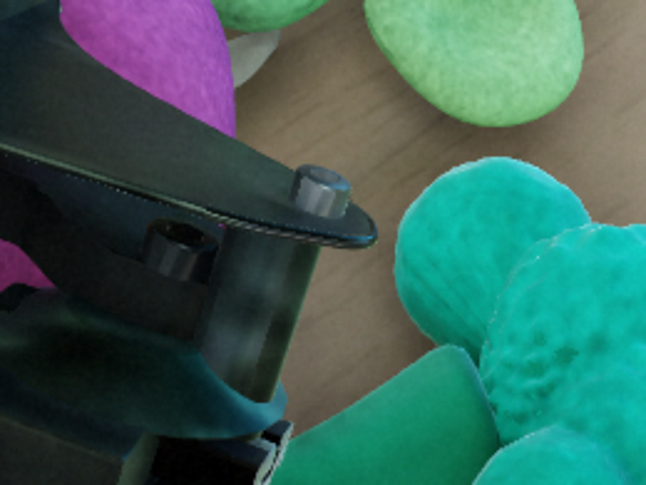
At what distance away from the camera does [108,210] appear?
178mm

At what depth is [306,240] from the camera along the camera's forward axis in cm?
16.2

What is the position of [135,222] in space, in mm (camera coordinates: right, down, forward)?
(-14, -2, 178)

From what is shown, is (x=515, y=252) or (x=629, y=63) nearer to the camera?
(x=515, y=252)

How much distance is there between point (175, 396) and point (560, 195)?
95mm

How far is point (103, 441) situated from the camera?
0.16m

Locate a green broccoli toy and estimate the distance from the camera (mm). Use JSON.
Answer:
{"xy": [587, 438], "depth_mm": 226}

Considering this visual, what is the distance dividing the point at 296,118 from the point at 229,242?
0.13m

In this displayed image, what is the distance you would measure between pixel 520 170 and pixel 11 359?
0.10 metres

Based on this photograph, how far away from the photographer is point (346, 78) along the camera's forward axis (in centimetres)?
29.9

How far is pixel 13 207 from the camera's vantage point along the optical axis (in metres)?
0.18

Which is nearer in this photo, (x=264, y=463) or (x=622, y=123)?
(x=264, y=463)

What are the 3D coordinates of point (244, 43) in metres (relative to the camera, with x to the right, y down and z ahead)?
(-0.009, -0.024, 0.278)

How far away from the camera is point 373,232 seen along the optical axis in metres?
0.17

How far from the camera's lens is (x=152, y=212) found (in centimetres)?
18.1

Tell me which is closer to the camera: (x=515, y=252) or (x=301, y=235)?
(x=301, y=235)

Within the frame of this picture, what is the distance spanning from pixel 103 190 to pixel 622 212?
11.8 centimetres

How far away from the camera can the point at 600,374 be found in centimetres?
23.1
